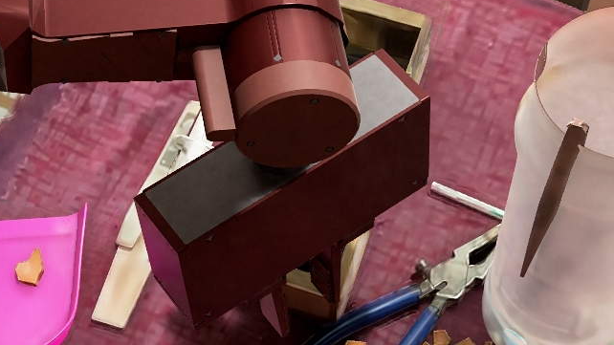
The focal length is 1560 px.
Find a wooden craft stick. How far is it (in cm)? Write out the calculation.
Location: (133, 266)
Edge pixels: (108, 273), (144, 287)
Size in the image = sqrt((144 - 108)**2 + (287 - 273)**2) = 39 px
Real size ~ 2.6 cm
Depth = focal length * real size / size in the image = 1560 * 2.6 / 39 = 104.0 cm
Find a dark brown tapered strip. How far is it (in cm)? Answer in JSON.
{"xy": [555, 191], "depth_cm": 82.4}
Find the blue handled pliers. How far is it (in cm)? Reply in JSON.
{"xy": [453, 288], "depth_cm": 101.2}
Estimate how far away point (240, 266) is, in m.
0.83
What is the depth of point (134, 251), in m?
1.04
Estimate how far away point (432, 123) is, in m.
1.10
